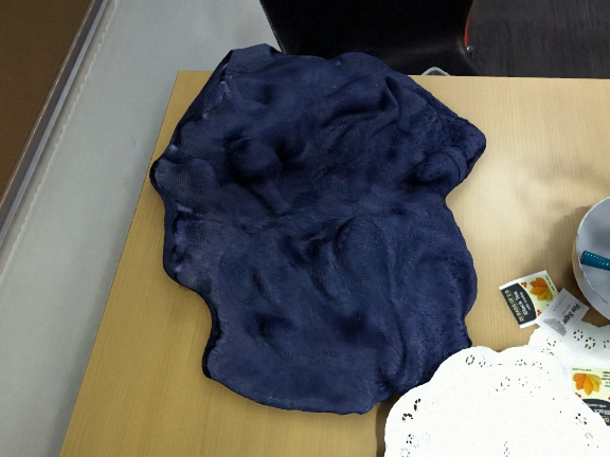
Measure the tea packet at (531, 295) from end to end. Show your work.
Physical span: about 4.8 cm
Edge pixels: (522, 277), (541, 314)
Span in the image = sqrt((541 - 522)^2 + (314 - 277)^2) = 42 px
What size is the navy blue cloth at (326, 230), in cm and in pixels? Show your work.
Physical span: about 37.2 cm
Edge pixels: (164, 221), (463, 238)
Span in the image = sqrt((463 - 164)^2 + (238 - 221)^2) = 299 px
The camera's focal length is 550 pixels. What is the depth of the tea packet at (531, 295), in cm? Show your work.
Distance = focal length * physical span / span in the image = 550 * 4.8 / 42 = 62.9 cm
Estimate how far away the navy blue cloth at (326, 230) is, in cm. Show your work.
Distance = focal length * physical span / span in the image = 550 * 37.2 / 299 = 68.4 cm
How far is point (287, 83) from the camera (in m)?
0.747
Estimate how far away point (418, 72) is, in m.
1.237
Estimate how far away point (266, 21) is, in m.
1.535
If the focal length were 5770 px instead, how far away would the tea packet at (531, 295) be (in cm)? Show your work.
Distance = focal length * physical span / span in the image = 5770 * 4.8 / 42 = 659.4 cm
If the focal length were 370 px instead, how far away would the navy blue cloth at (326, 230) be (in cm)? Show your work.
Distance = focal length * physical span / span in the image = 370 * 37.2 / 299 = 46.0 cm
